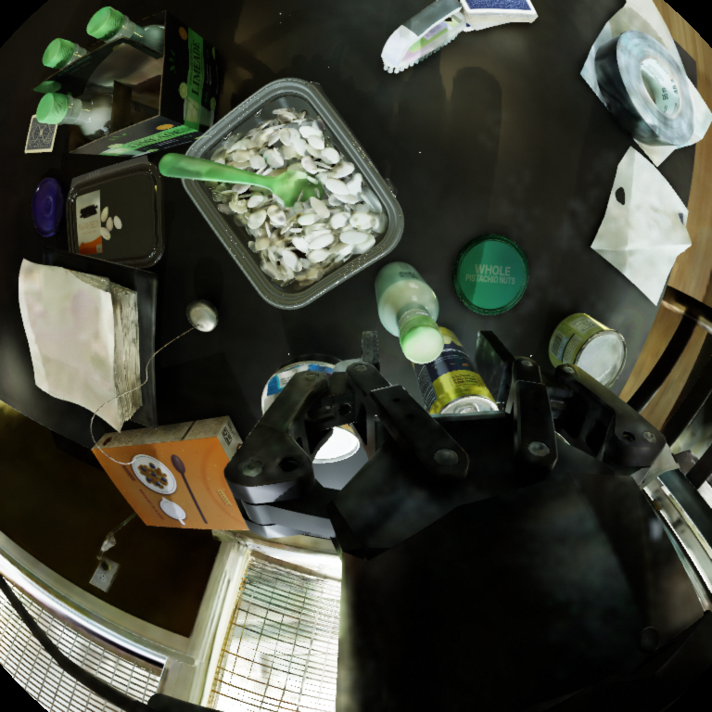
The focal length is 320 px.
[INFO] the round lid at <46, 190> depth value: 10.5 inches.
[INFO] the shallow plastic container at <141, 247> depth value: 12.3 inches.
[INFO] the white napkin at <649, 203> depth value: 10.3 inches.
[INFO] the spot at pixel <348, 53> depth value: 8.9 inches.
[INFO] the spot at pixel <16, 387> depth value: 16.9 inches.
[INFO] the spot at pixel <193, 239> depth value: 12.4 inches.
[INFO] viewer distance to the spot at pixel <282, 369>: 12.0 inches.
